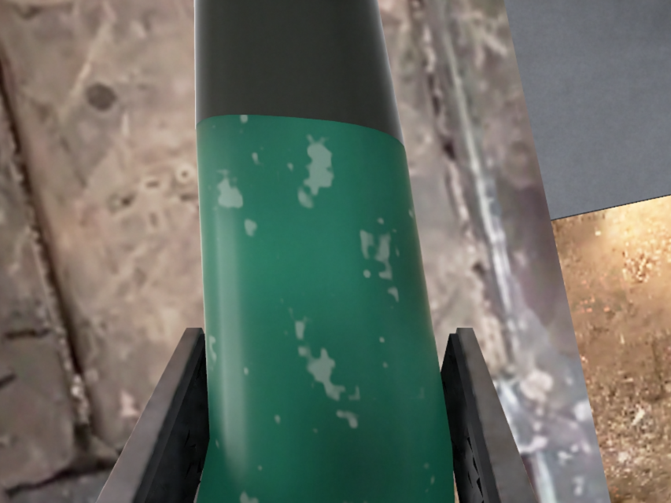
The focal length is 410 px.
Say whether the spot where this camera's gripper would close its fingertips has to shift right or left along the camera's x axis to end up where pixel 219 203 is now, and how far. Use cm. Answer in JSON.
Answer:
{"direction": "left", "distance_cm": 2.4}

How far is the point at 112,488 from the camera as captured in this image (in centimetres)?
7.7

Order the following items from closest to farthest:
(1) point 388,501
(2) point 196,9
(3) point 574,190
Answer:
(1) point 388,501 < (2) point 196,9 < (3) point 574,190

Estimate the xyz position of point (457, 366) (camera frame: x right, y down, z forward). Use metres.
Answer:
(0.029, 0.027, 0.095)

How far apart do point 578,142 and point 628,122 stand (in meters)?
0.07

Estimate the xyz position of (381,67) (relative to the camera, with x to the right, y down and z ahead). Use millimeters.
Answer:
(11, -43, 96)

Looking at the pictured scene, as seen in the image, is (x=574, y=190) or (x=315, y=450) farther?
(x=574, y=190)

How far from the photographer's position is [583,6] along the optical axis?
51.0 cm

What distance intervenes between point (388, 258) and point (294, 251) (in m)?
0.02

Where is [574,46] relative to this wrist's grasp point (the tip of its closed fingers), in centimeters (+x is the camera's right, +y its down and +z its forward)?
(31.0, -29.5, 40.0)

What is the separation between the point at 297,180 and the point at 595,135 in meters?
0.57

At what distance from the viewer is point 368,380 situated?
0.267 feet

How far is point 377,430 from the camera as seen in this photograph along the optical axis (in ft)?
0.26

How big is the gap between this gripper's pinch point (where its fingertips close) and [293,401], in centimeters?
3.2

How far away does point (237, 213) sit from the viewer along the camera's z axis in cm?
8.7

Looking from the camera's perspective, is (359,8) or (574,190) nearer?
(359,8)

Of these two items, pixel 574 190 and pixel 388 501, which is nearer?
pixel 388 501

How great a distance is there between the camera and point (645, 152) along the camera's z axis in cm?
51.2

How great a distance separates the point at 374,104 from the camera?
0.300 ft

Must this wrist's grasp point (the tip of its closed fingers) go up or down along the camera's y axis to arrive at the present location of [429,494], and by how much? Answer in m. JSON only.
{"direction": "down", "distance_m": 0.019}

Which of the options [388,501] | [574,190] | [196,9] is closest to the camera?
[388,501]

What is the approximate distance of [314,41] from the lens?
0.09m

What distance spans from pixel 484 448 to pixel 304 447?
1.40 inches

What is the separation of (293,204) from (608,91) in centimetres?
59.4

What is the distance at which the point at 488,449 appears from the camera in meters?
0.08

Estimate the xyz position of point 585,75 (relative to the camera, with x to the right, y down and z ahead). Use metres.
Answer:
(0.324, -0.228, 0.513)

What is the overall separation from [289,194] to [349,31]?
41mm
